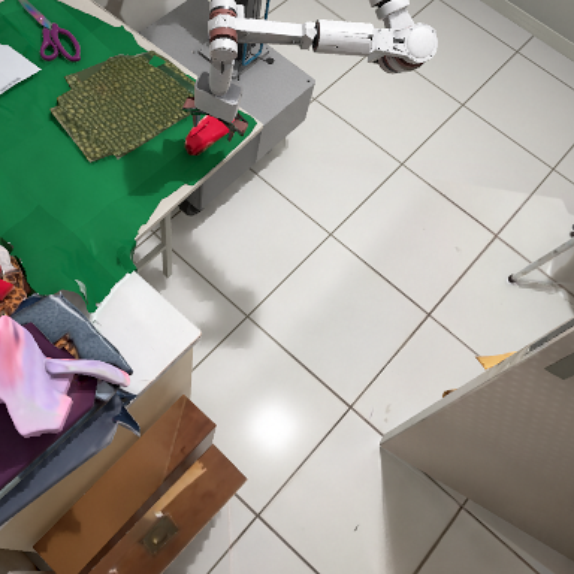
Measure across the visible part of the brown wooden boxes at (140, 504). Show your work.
Real span ≈ 24.8 cm
Edges: (107, 471), (185, 548)
Apparent span = √((185 − 107)² + (548 − 471)²) = 110 px
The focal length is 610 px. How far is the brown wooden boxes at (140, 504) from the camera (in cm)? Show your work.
Depth = focal length × real span ÷ apparent span = 610 × 24.8 ÷ 110 = 137.5 cm
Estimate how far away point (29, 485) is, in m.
1.007
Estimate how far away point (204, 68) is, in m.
2.043
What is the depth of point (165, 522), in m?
1.369
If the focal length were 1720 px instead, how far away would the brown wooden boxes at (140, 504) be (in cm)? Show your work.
Depth = focal length × real span ÷ apparent span = 1720 × 24.8 ÷ 110 = 387.8 cm
